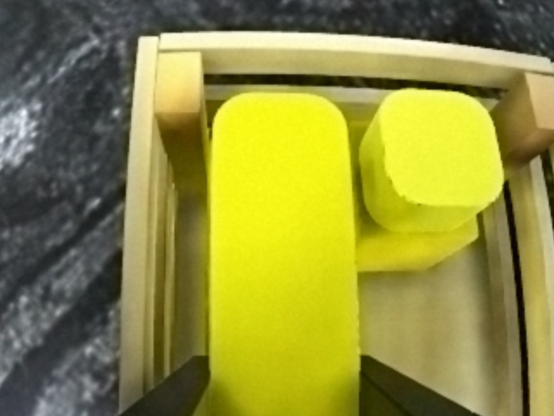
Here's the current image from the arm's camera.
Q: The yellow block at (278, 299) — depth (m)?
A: It's 0.097 metres away.
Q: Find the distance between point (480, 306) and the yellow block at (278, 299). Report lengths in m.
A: roughly 0.092 metres
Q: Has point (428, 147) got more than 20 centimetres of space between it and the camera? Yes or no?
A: no
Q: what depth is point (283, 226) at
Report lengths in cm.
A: 10.2 centimetres.
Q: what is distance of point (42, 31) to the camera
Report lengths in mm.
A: Estimated at 185 millimetres.
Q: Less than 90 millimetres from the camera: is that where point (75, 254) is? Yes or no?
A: no
